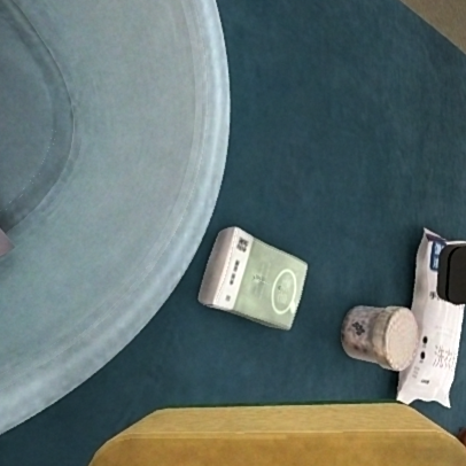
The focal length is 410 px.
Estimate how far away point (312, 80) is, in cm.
34.9
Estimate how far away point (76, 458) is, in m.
0.225
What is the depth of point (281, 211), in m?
0.326
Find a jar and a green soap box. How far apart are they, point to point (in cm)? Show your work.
Jar: at (355, 319), depth ≈ 36.7 cm
Green soap box: at (271, 272), depth ≈ 28.6 cm
Offset across the image ≈ 8.7 cm
Depth offset = 36.7 - 28.6 = 8.1 cm
Straight-line distance = √(offset across the image² + depth offset²) = √(8.7² + 8.1²) = 11.9 cm
